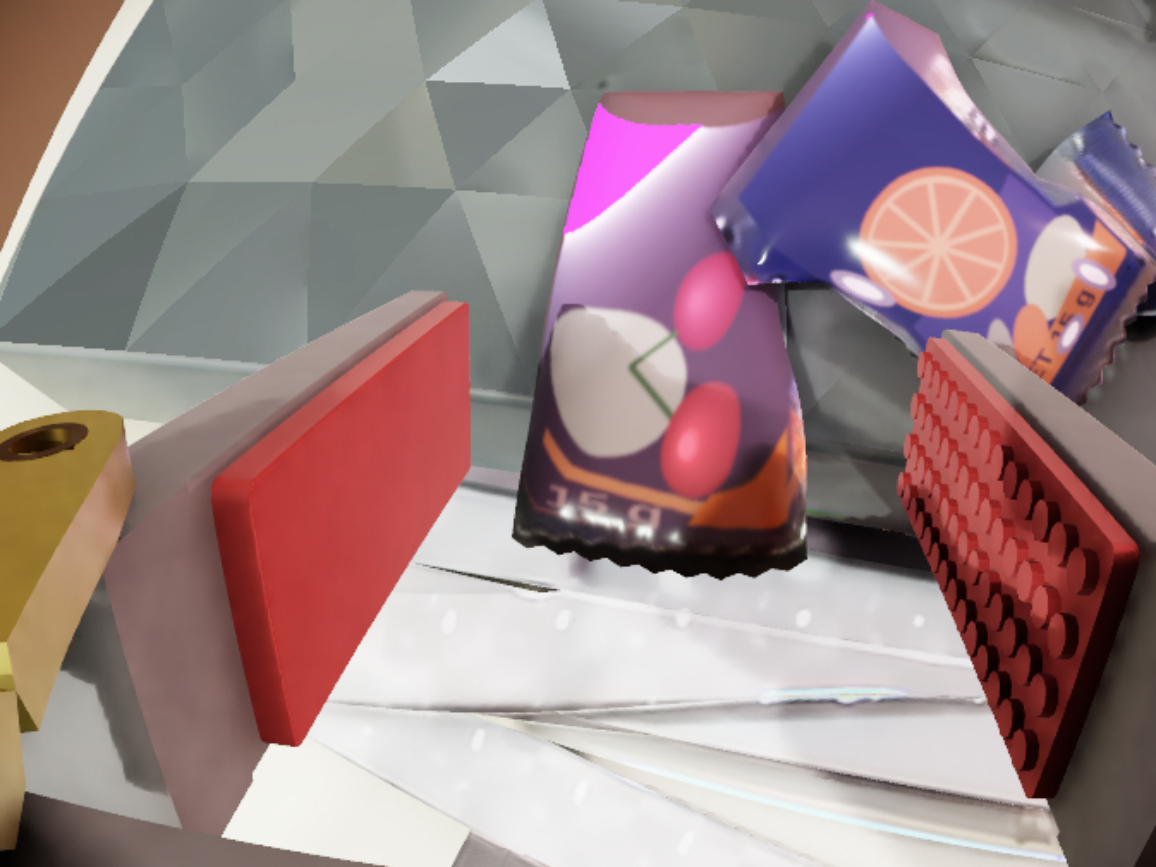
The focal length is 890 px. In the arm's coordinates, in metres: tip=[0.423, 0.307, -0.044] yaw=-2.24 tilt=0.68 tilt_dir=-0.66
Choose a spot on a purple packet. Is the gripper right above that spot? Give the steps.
Purple packet: at (699, 369)
Going straight down, the gripper lands at: (687, 436)
Gap right in the picture ≈ 0.001 m
Gap up in the picture ≈ 0.011 m
Picture right, in the arm's axes = (cos(yaw), sin(yaw)) = (cos(-2.24), sin(-2.24)) = (-0.620, -0.784)
Picture up, in the arm's axes = (-sin(yaw), cos(yaw)) = (0.784, -0.620)
Move = gap right * picture right + gap up * picture up = 0.001 * (-0.620, -0.784) + 0.011 * (0.784, -0.620) = (0.008, -0.008) m
Target = tip + move = (0.423, 0.307) + (0.008, -0.008) = (0.431, 0.299) m
Length of the move = sqrt(0.008^2 + (-0.008)^2) = 0.011 m
Lined up (within 0.02 m)? 0.011 < 0.02, so yes
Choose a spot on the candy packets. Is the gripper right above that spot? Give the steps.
Candy packets: at (962, 241)
Going straight down, the gripper lands at: (687, 436)
Gap right in the picture ≈ 0.040 m
Gap up in the picture ≈ 0.037 m
Picture right, in the arm's axes = (cos(yaw), sin(yaw)) = (cos(-2.24), sin(-2.24)) = (-0.620, -0.784)
Picture up, in the arm's axes = (-sin(yaw), cos(yaw)) = (0.784, -0.620)
Move = gap right * picture right + gap up * picture up = 0.040 * (-0.620, -0.784) + 0.037 * (0.784, -0.620) = (0.004, -0.054) m
Target = tip + move = (0.423, 0.307) + (0.004, -0.054) = (0.427, 0.253) m
Length of the move = sqrt(0.004^2 + (-0.054)^2) = 0.054 m
Lined up (within 0.02 m)? 0.054 >= 0.02, so no
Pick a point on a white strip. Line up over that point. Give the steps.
White strip: at (607, 639)
Going straight down, the gripper lands at: (687, 436)
Gap right in the picture ≈ -0.013 m
Gap up in the picture ≈ -0.024 m
Picture right, in the arm's axes = (cos(yaw), sin(yaw)) = (cos(-2.24), sin(-2.24)) = (-0.620, -0.784)
Picture up, in the arm's axes = (-sin(yaw), cos(yaw)) = (0.784, -0.620)
Move = gap right * picture right + gap up * picture up = -0.013 * (-0.620, -0.784) + (-0.024) * (0.784, -0.620) = (-0.011, 0.025) m
Target = tip + move = (0.423, 0.307) + (-0.011, 0.025) = (0.412, 0.332) m
Length of the move = sqrt((-0.011)^2 + 0.025^2) = 0.027 m
Lined up before the move (within 0.02 m)? 0.027 >= 0.02, so no
